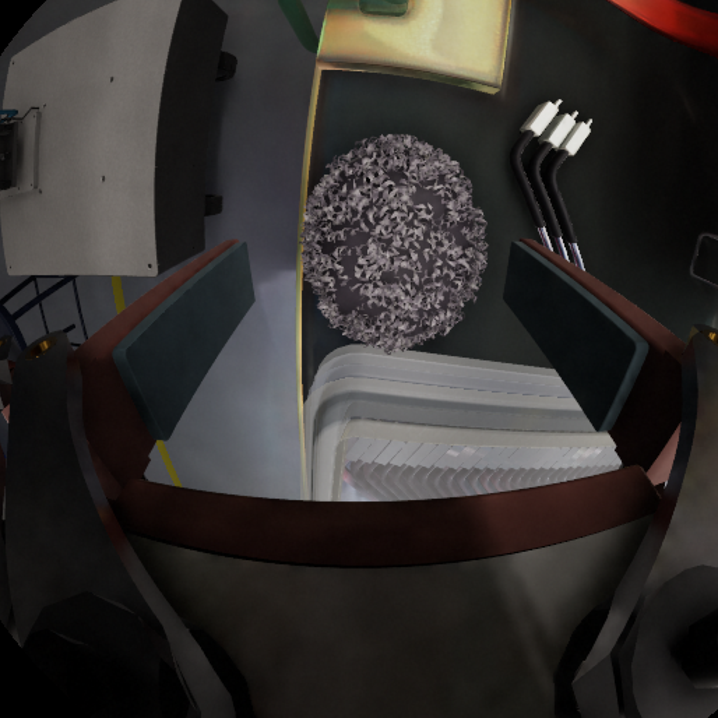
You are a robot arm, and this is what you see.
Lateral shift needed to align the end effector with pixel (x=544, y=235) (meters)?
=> Maybe 0.079 meters to the right.
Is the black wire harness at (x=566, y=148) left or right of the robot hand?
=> I'd say right.
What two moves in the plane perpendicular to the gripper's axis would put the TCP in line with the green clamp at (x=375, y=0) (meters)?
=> It's 0.001 meters to the left and 0.104 meters up in the gripper's frame.
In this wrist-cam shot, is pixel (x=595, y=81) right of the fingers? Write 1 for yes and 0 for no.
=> 1
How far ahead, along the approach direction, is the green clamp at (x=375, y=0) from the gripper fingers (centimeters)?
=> About 3.8 centimeters.
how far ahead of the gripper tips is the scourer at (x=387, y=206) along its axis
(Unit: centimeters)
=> Roughly 1.3 centimeters ahead of the tips.
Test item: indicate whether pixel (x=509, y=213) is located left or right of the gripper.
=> Easy: right.
